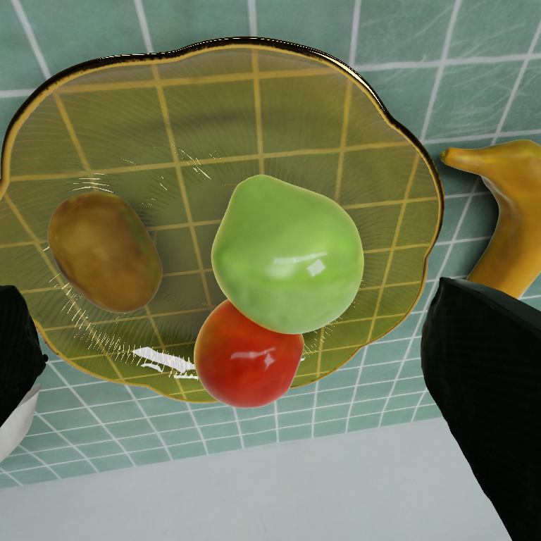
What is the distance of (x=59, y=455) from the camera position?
368 millimetres

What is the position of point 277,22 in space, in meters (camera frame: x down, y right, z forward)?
(-0.110, 0.003, 0.139)

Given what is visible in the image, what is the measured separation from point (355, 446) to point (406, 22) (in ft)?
1.480

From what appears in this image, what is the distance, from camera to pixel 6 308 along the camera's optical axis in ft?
0.216

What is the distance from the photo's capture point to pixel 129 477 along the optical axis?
1.341 ft

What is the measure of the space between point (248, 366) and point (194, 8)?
17.4 centimetres

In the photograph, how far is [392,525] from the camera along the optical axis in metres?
0.357

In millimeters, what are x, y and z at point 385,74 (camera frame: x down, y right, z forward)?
(-99, 58, 158)

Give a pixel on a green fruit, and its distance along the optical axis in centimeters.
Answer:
[278, 229], 13.3 centimeters

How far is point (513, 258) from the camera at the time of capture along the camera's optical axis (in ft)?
0.708

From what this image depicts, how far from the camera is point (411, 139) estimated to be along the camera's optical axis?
141 mm

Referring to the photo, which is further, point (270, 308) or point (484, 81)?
point (484, 81)

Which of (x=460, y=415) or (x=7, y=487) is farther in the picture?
(x=7, y=487)

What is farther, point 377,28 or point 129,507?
point 129,507

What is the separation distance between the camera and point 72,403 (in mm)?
304

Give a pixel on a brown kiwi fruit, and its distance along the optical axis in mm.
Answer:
[81, 236], 141 mm

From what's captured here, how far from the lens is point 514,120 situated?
18.3 centimetres

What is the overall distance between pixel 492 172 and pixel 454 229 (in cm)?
5.7

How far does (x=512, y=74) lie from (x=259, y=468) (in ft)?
1.505
